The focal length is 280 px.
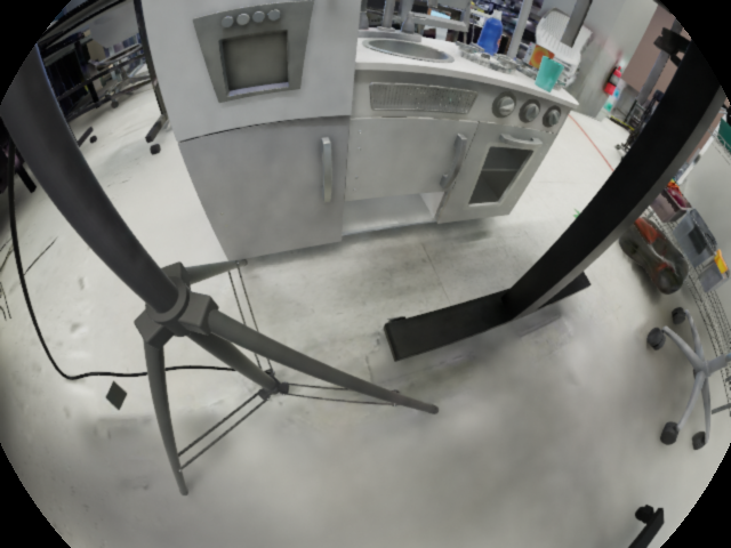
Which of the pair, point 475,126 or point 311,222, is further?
point 311,222

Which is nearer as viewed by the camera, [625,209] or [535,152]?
[625,209]

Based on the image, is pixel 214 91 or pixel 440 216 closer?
pixel 214 91

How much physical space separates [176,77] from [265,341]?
33.5cm

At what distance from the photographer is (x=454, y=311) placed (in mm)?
516

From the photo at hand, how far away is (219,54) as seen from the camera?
0.22 m

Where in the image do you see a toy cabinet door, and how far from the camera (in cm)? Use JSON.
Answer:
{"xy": [375, 145], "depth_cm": 42.4}

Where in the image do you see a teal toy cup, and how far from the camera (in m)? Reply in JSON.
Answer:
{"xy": [545, 77], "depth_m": 0.362}

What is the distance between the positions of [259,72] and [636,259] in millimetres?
1366

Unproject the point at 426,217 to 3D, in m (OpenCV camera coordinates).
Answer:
(0.151, -0.140, 0.667)

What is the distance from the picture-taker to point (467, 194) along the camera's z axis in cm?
59.9

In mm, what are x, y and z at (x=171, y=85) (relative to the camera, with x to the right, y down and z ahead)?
(-242, -237, 230)

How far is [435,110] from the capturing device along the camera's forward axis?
1.266 feet

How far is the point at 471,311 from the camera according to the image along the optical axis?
1.703ft

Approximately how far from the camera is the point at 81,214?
0.07 metres

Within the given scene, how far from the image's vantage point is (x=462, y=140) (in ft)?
1.42

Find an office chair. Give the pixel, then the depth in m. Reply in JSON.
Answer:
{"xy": [657, 341], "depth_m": 0.556}

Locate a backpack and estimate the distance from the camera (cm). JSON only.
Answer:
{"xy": [635, 242], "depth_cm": 73.9}

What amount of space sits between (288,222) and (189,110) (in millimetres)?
286

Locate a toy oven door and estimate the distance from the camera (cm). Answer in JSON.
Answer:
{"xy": [498, 158], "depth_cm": 52.7}

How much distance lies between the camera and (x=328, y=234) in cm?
58.5

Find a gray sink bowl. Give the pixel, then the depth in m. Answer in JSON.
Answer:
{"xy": [431, 56], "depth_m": 0.410}

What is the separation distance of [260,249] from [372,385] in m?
0.39
